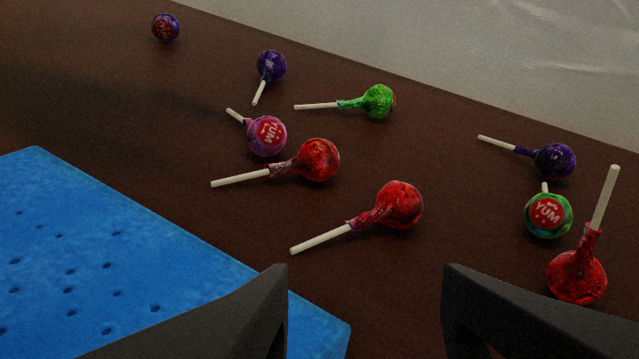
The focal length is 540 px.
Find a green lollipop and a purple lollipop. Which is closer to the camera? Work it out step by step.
Green lollipop: at (542, 209), depth ≈ 30.0 cm
Purple lollipop: at (559, 166), depth ≈ 36.5 cm
Depths: 30.0 < 36.5
Closer to the camera: green lollipop
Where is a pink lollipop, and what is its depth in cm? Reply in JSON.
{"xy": [259, 135], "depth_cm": 33.3}
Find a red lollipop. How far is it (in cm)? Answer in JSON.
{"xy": [396, 199], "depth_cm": 28.4}
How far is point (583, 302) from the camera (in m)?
0.252
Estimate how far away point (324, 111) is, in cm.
43.0
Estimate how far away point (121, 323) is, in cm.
18.9
